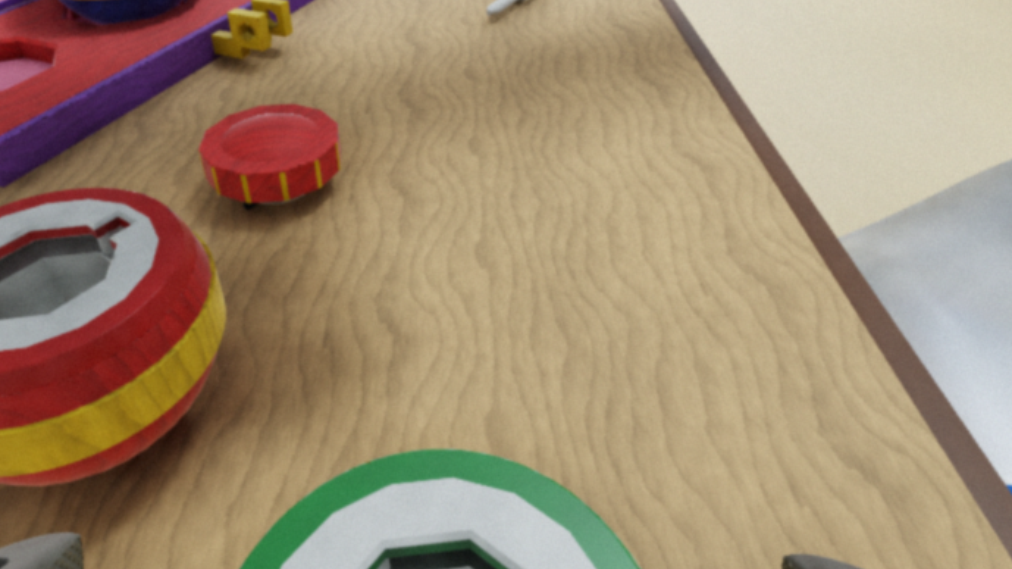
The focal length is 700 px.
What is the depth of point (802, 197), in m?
0.237
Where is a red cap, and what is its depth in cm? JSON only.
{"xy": [254, 138], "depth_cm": 22.6}
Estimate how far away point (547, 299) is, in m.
0.198
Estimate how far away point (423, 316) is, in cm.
19.3
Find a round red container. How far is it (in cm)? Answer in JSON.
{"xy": [112, 338], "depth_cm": 12.5}
